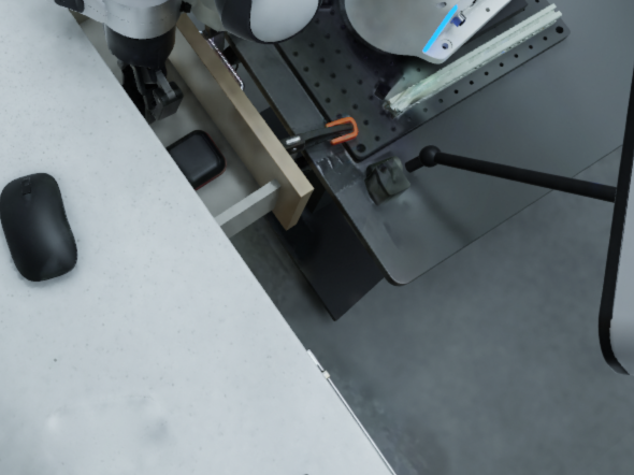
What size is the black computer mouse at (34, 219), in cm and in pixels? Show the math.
Physical span: about 11.1 cm
Opposite edges: (21, 176), (52, 278)
Apparent span = sqrt((52 - 21)^2 + (278 - 176)^2) = 107 px
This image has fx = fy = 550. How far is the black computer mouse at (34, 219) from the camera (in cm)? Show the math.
Distance = focal length * physical span / apparent span = 550 * 11.1 / 107 = 57.1 cm
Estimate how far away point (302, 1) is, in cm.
44.5
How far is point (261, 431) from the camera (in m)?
0.531
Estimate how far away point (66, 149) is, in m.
0.571
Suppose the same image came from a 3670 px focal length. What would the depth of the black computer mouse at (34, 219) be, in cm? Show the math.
Distance = focal length * physical span / apparent span = 3670 * 11.1 / 107 = 380.7 cm
